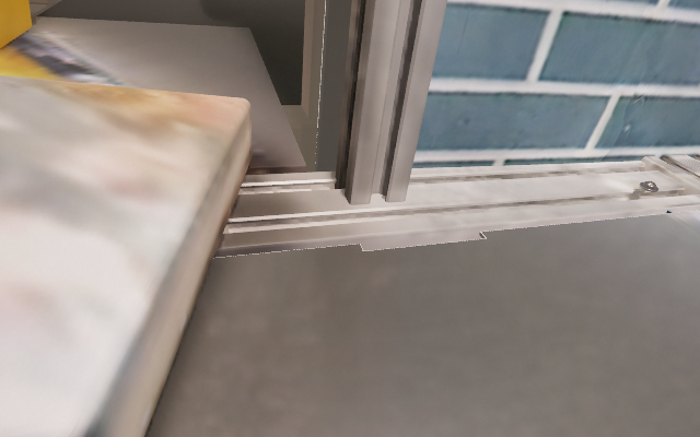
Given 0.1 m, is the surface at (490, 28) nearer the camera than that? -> no
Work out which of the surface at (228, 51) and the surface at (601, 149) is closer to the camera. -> The nearer one is the surface at (601, 149).
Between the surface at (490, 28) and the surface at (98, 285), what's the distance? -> 0.198 m
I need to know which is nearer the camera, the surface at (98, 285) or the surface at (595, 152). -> the surface at (98, 285)
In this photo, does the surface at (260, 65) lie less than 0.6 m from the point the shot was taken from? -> yes
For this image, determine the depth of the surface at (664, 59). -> Roughly 0.240 m.
